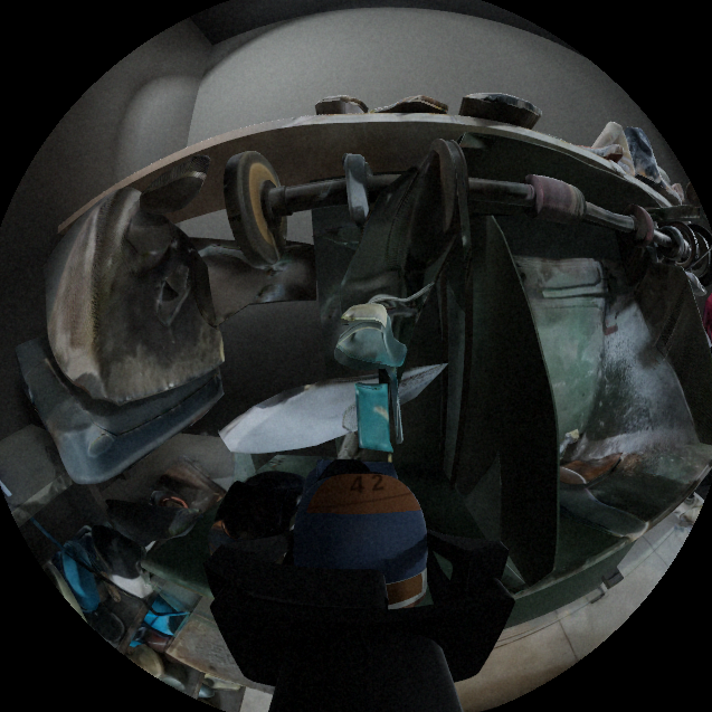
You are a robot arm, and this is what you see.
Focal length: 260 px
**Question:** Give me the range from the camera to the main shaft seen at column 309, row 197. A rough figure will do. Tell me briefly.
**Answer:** 30 cm from the camera.

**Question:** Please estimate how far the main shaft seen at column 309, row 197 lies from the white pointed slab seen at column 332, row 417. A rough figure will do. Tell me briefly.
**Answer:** Looks like 38 cm.

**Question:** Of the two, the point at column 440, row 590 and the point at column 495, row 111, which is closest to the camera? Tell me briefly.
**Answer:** The point at column 440, row 590 is nearer.

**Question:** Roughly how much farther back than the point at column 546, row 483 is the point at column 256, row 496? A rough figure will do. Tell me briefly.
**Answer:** Approximately 9 cm.

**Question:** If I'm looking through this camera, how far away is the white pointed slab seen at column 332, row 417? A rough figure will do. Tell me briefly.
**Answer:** Roughly 49 cm.

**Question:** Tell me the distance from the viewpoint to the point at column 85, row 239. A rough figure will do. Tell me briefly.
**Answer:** Depth: 15 cm.

